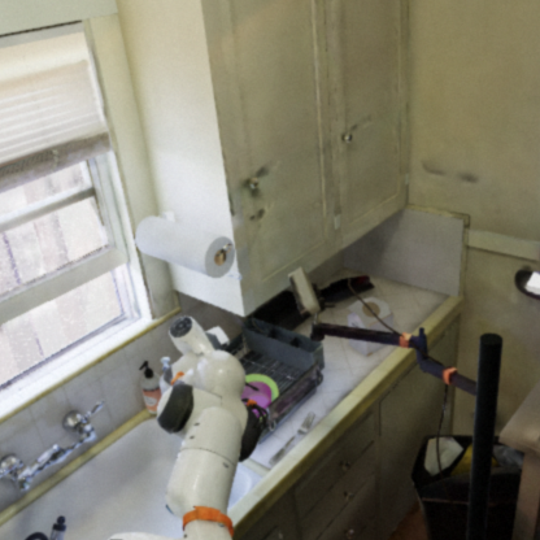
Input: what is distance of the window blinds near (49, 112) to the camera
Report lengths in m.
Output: 1.44m
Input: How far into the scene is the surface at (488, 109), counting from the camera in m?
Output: 1.96m
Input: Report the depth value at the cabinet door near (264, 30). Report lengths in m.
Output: 1.51m
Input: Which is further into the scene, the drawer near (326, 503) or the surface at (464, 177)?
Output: the surface at (464, 177)
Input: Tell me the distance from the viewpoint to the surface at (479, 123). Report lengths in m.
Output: 2.00m
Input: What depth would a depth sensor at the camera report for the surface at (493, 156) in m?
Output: 2.01m
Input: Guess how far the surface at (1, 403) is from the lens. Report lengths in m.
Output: 1.58m
